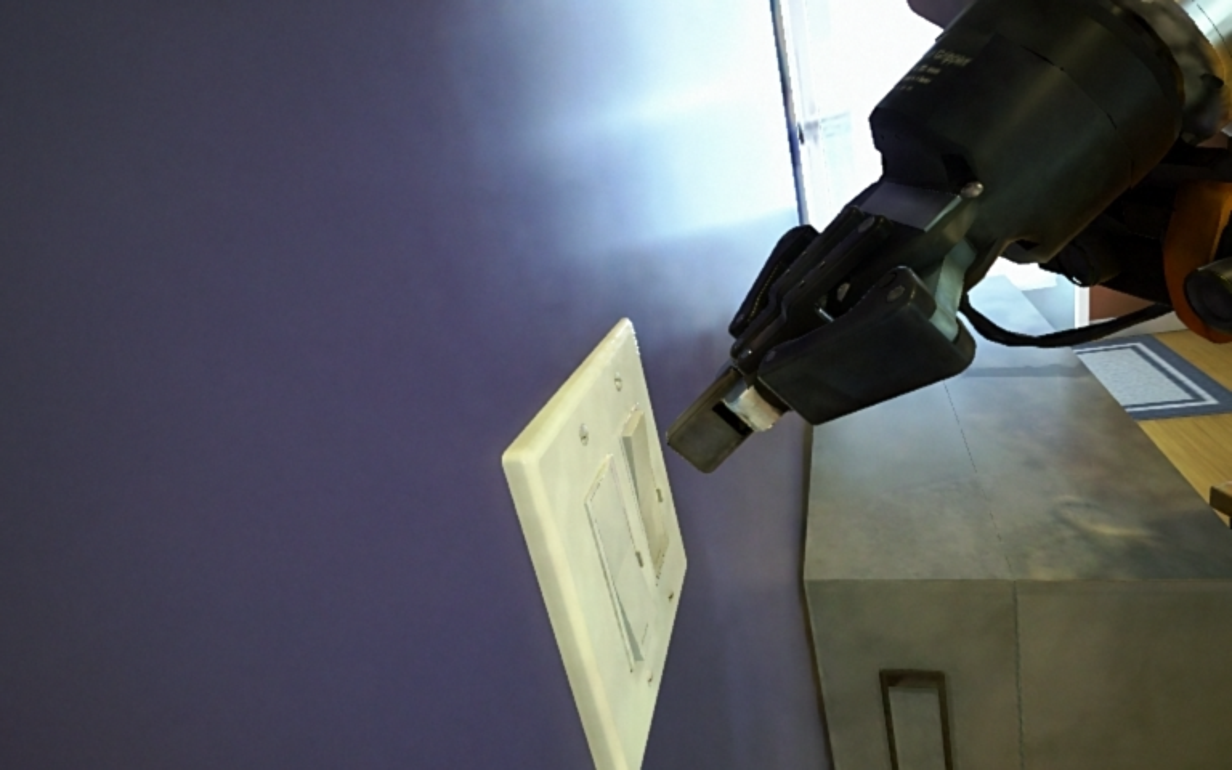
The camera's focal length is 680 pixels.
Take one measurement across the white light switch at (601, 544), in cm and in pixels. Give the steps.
Physical size ≈ 12.5 cm
Opposite edges: (564, 383), (646, 739)
Size in the image = √((646 − 564)² + (739 − 383)²) = 365 px
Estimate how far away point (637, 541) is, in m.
0.251
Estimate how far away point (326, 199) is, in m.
0.125
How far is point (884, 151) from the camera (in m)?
0.236
